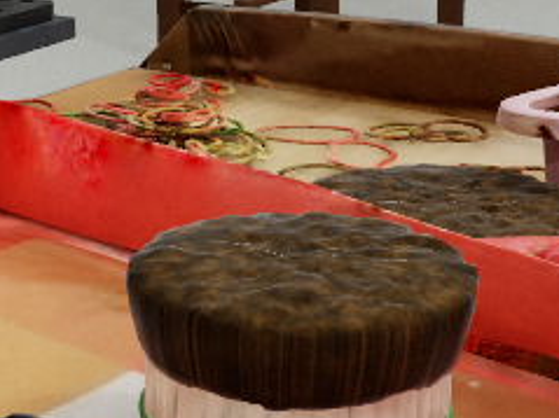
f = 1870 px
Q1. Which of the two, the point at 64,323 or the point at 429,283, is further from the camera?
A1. The point at 64,323.

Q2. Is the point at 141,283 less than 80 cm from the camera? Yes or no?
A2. Yes

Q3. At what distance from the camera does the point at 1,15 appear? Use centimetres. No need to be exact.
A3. Roughly 104 cm from the viewpoint.

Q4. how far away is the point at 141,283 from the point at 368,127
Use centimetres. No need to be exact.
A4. approx 48 cm

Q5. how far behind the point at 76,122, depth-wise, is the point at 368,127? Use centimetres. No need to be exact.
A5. Roughly 33 cm farther from the camera.

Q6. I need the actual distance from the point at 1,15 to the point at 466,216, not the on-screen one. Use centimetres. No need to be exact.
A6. Just about 51 cm.

